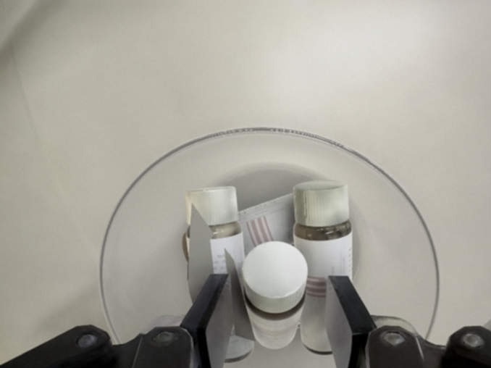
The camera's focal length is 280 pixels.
How should I move — left/right, up/down — so the gripper aims at the surface at (403, 30) (centimetres)? Use signs: + is right and up. 7.6, 13.4
How far does the hand have to reach forward to get level with the surface at (77, 323) (centimetres)? 5.2
For the TCP to reach the flat grey scrap at (198, 250), what translation is needed in the TCP frame (centimetres)? Use signs: + is right and up and forward. -3.0, 1.7, 0.5
If the end effector travels 3 cm straight along where it's pointed, does it stop short of the surface at (403, 30)? yes
